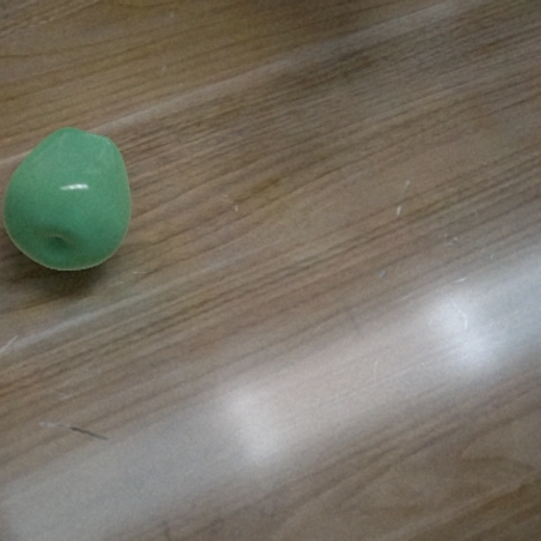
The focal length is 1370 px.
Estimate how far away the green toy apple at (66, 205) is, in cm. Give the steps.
Physical span ≈ 7.8 cm
Opposite edges: (66, 126), (66, 270)
Span in the image = 270 − 126 = 144 px
Distance = focal length × physical span ÷ span in the image = 1370 × 7.8 ÷ 144 = 74.2 cm
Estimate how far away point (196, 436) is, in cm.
73.2
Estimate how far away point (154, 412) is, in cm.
73.7
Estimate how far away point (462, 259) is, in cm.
77.6
